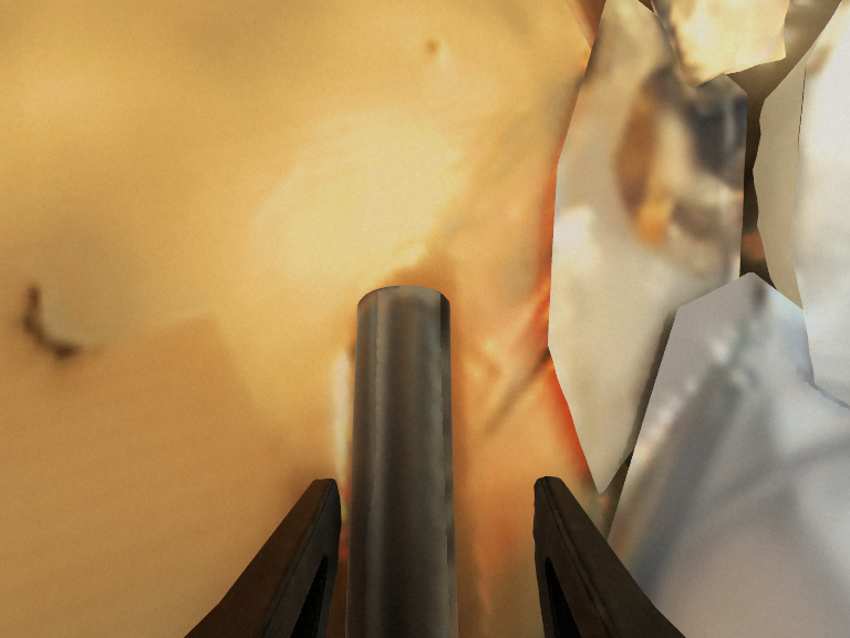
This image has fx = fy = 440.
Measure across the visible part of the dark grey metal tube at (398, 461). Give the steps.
Physical span ≈ 2.5 cm
Endpoints: (351, 461), (452, 461)
Apparent span = 452 - 351 = 101 px
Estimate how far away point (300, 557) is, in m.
0.073
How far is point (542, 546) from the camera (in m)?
0.091
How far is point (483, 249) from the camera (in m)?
0.145
